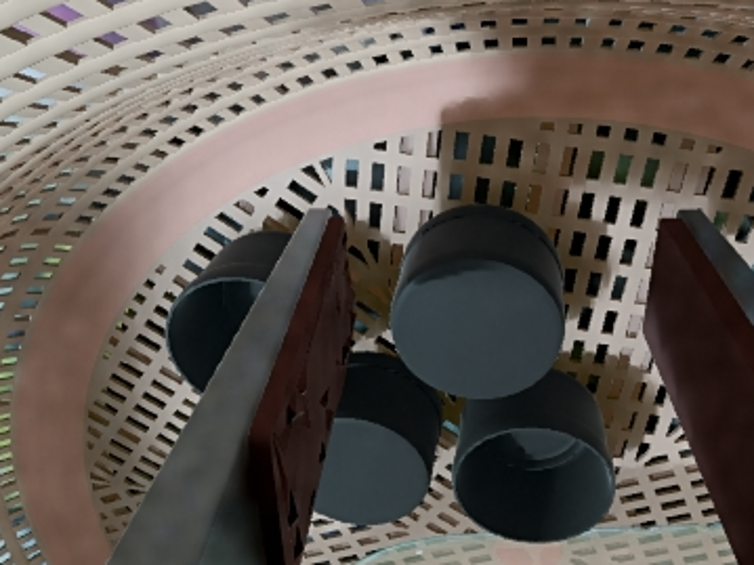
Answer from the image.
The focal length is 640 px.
(1) How wide should I open the fingers to get around the black cap at (471, 274) in inches? Leave out the unit.
Solution: 1.2
(2) Which lies at a shorter distance from the camera: the black cap at (471, 274) or the pink colander at (64, 385)?
Solution: black cap
(3) Between the pink colander at (64, 385) and the black cap at (471, 274), what's the distance in inches? Leave out the unit.
Solution: 4.4
